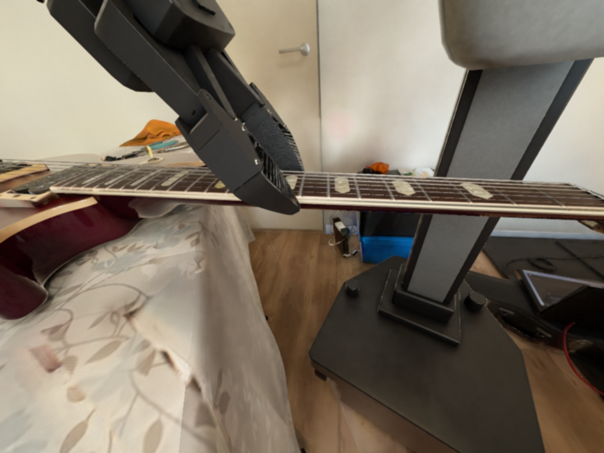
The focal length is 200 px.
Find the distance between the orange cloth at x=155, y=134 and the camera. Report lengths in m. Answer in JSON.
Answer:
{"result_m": 0.706}
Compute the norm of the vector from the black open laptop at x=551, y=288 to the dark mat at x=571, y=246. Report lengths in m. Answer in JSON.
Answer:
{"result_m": 0.686}
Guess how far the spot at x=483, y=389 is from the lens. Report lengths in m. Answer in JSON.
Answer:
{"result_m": 0.544}
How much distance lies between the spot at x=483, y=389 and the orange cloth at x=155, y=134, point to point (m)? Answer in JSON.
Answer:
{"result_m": 1.297}
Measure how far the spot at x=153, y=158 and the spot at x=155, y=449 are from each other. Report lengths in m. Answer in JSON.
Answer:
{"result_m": 0.289}
